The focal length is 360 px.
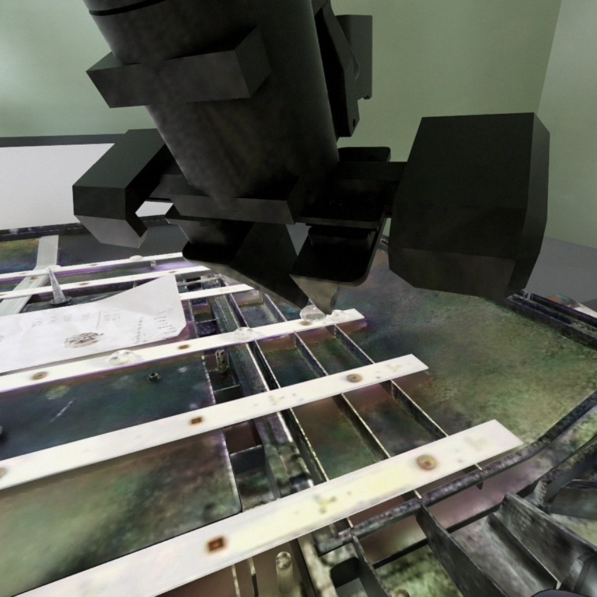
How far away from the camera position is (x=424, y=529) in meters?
0.14

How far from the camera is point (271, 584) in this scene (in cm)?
13.0

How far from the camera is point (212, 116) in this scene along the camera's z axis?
0.313ft

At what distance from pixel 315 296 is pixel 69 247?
424 mm

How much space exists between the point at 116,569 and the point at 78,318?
21.4cm

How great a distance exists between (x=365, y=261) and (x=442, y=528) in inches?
3.96

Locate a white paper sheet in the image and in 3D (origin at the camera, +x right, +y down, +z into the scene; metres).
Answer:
(89, 334), at (-0.148, 0.026, 0.254)

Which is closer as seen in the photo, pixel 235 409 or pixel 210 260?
pixel 210 260

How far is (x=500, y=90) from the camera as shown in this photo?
100.4 centimetres

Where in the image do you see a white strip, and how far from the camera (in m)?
[160, 577], 0.118 m

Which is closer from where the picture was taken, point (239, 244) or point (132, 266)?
point (239, 244)

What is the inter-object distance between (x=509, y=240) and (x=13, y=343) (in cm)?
30.6

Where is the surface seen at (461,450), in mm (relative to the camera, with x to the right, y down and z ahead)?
(72, 68, 160)

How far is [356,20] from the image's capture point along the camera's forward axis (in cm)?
13.7

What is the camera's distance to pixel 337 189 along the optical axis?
5.08 inches

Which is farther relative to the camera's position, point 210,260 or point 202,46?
point 210,260

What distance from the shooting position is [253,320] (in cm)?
31.3

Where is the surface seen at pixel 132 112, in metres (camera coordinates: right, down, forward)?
(-0.335, -0.375, 0.726)

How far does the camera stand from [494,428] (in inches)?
6.73
